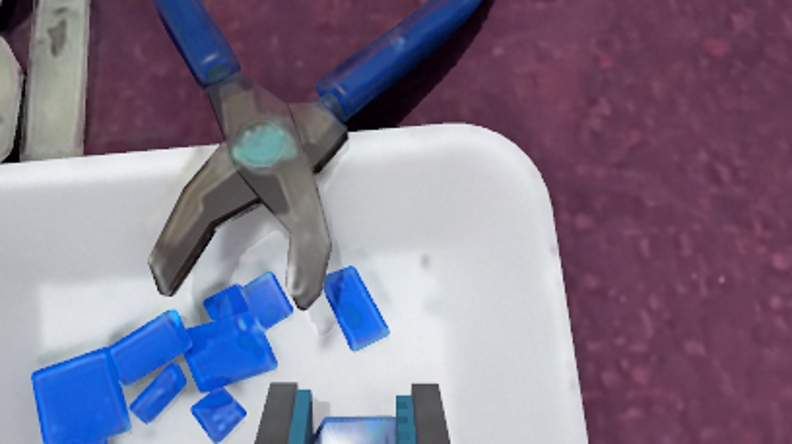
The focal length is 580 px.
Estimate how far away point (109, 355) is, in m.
0.14
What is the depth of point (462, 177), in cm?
14.3
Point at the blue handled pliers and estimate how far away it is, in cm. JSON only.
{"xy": [245, 179], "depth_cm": 13.1}
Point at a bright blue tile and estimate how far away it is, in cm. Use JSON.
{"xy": [142, 349], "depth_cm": 14.4}
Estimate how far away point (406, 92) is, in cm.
16.6
